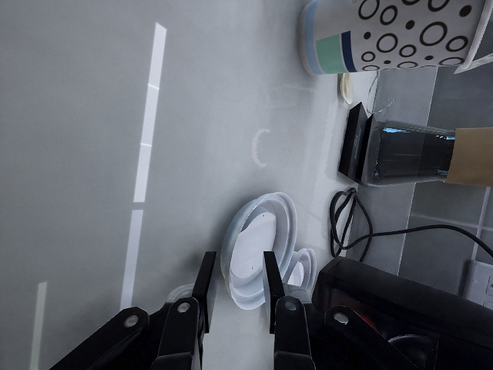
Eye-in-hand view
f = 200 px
Operator: Estimate the sideways and vertical offset of the black coffee grinder at 471,351 from the gripper's line of sight. Answer in a sentence.
Robot: I'd say 0.262 metres right and 0.163 metres down.
Operator: Left or right: where is the black scale at 350,166 relative to the jaws? Tell me briefly.
Robot: Right, judging by the image.
Operator: Give me the depth of the spoon at 345,92. Tell me briefly.
Robot: 0.290 metres.
Operator: how far ahead along the gripper direction is the surface at 273,55
Tell me briefly.
Robot: About 0.067 metres along the axis.
Operator: Looking down the gripper's axis, how far ahead of the tips is the black power cord at 487,249? Tell me briefly.
Robot: Approx. 0.150 metres.
Operator: Which is nearer to the fingers' tips: the glass coffee maker at 452,161 or the surface at 247,286? Tell me briefly.
Robot: The nearer one: the surface at 247,286.
